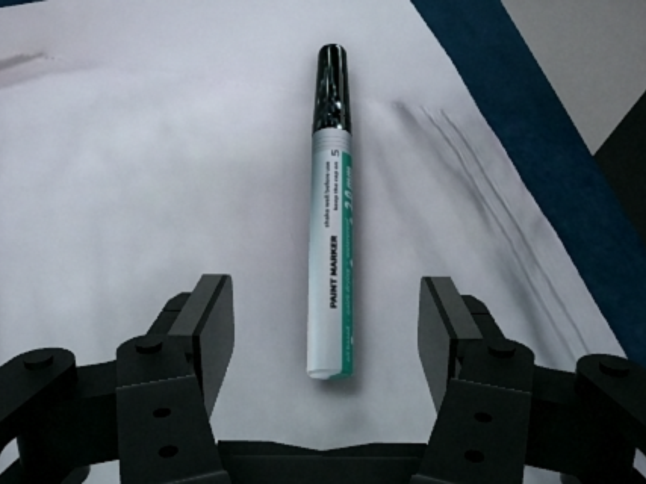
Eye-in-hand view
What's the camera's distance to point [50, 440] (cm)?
10.8cm

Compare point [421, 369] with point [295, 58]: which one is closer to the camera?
Point [421, 369]

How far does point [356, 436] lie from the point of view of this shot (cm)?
21.5cm

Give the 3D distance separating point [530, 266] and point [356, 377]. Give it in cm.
8.1cm

